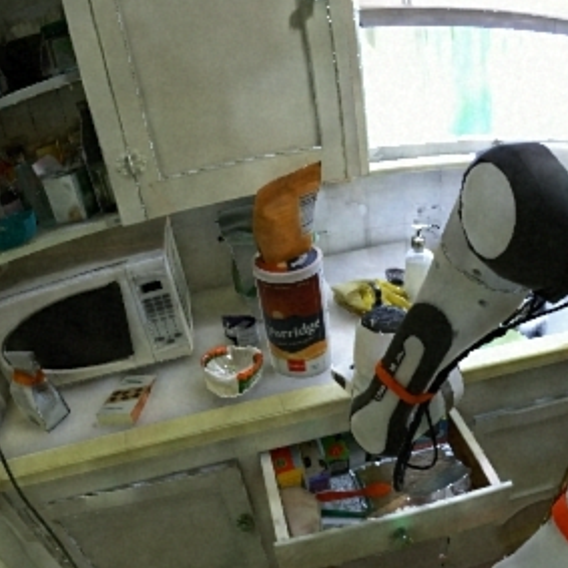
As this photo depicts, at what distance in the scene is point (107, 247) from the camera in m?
1.085

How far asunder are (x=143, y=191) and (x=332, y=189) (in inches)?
22.45

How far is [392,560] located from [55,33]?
1537mm

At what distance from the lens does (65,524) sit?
95.8 cm

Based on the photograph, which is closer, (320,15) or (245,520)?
(320,15)

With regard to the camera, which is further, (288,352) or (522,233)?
(288,352)

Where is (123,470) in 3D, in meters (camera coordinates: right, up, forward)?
(-0.326, -0.360, 0.915)

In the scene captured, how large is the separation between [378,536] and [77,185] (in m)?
0.882

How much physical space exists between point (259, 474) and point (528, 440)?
0.678m

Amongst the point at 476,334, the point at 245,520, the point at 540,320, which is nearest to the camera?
the point at 476,334

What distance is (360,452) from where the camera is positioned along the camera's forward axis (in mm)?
1037

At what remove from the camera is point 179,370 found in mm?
1071

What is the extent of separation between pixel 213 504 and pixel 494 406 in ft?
2.197

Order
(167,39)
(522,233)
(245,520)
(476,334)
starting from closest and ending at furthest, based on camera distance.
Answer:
(522,233), (476,334), (167,39), (245,520)

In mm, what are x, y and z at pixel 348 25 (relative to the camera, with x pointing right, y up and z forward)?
(113, 488, 852)

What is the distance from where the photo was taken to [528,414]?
41.51 inches

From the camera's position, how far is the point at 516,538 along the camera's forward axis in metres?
1.357

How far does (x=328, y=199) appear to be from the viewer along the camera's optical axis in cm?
135.0

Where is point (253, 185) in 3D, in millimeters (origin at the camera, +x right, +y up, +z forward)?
(-57, 192, 965)

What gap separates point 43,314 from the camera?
98.3 centimetres

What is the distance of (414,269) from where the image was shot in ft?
3.683

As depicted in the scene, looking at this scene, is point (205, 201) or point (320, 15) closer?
point (320, 15)

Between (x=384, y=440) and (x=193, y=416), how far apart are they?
0.450 meters
